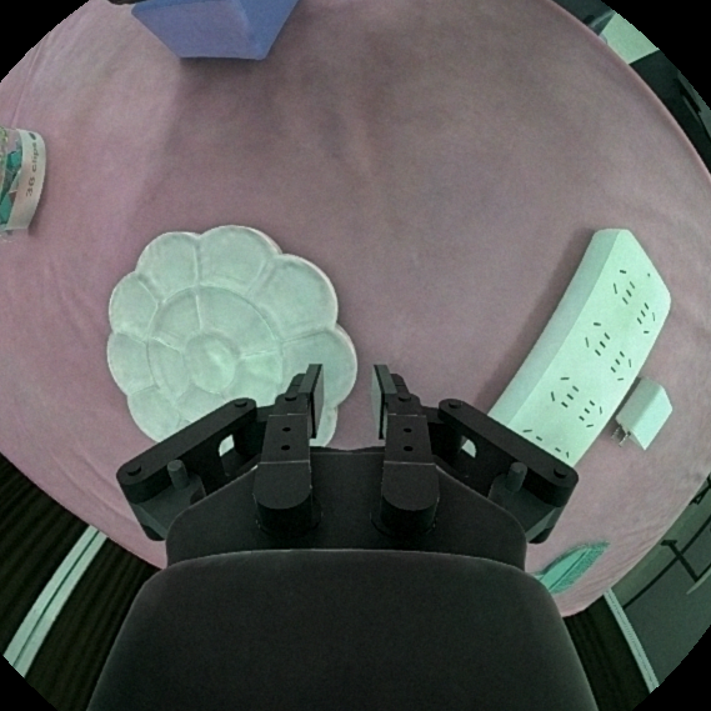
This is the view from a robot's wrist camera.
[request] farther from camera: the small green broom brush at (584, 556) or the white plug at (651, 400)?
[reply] The small green broom brush
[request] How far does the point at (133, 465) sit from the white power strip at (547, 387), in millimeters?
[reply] Roughly 209 mm
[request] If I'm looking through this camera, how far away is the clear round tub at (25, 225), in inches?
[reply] Roughly 5.5 in
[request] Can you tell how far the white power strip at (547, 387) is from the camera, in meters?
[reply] Roughly 0.167 m
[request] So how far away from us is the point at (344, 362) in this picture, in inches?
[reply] Roughly 7.0 in
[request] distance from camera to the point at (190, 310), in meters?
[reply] Roughly 0.169 m
